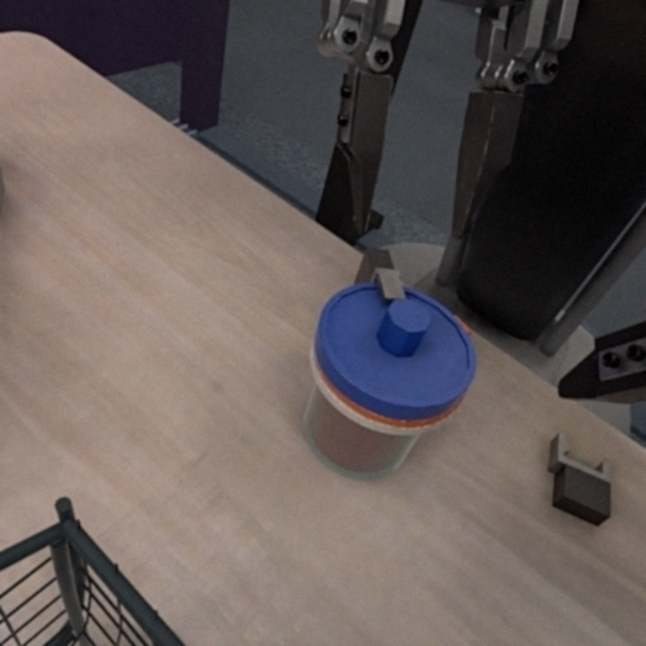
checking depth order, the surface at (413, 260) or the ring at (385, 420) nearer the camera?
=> ring at (385, 420)
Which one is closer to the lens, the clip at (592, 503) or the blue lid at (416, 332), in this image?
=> blue lid
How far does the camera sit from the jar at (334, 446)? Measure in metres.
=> 0.265
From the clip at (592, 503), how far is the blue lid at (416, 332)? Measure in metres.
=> 0.138
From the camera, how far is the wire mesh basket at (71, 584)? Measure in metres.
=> 0.138
